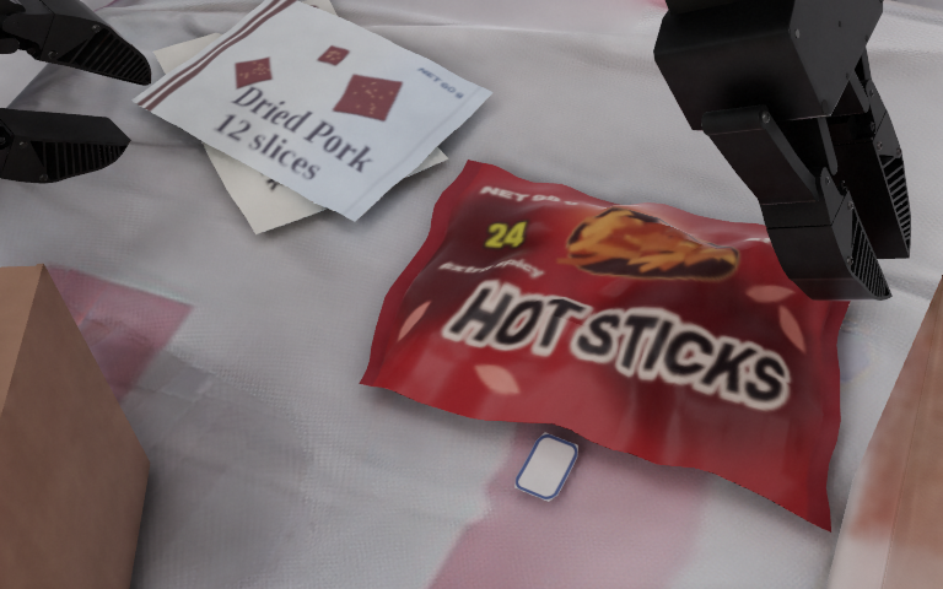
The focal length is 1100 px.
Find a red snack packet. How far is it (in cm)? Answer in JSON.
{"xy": [593, 312], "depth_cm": 49.4}
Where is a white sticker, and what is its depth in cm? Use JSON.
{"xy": [543, 458], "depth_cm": 48.2}
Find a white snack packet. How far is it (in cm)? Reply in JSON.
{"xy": [329, 85], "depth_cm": 62.9}
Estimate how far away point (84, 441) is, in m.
0.417
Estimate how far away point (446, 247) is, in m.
0.544
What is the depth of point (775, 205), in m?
0.430
